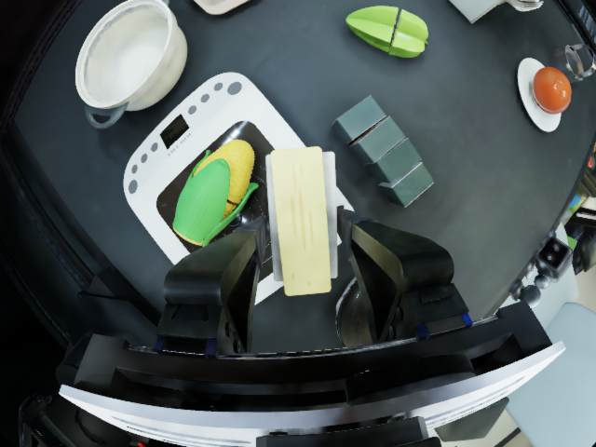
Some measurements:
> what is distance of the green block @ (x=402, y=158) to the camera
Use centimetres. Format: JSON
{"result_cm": 19.0}
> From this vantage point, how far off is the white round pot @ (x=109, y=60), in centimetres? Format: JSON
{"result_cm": 19.0}
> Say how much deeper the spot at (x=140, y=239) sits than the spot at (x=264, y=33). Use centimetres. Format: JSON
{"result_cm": 4.0}
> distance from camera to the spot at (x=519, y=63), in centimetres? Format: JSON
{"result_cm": 19.7}
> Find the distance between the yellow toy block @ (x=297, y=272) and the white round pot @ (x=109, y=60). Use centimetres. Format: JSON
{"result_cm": 29.8}
